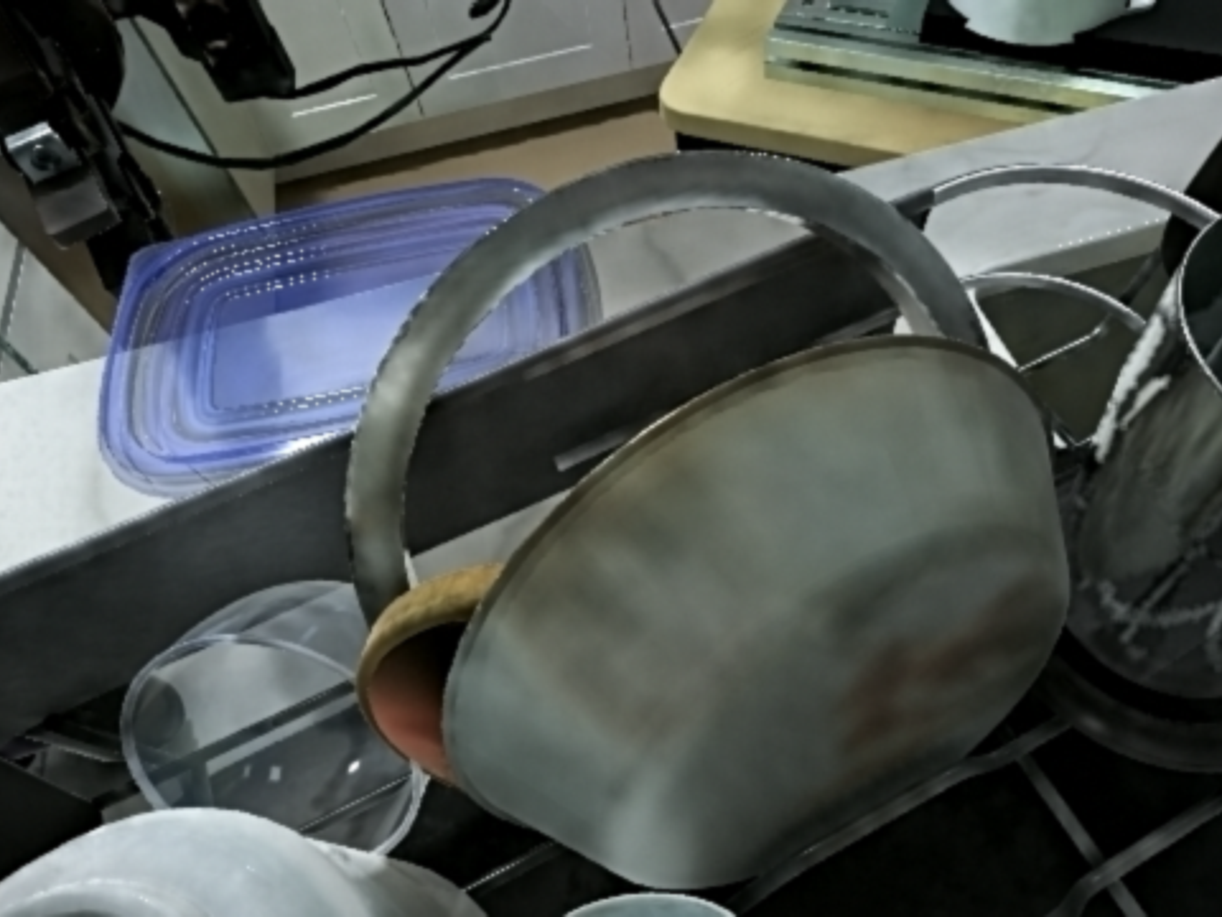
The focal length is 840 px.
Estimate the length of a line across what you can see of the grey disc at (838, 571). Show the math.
Physical size ≈ 12.4 cm
Opposite edges: (465, 789), (1053, 446)
Apparent size = √((1053 - 465)² + (789 - 446)²) = 681 px
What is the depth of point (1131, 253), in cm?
38.3
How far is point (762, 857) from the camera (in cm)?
17.0
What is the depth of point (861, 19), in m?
0.741
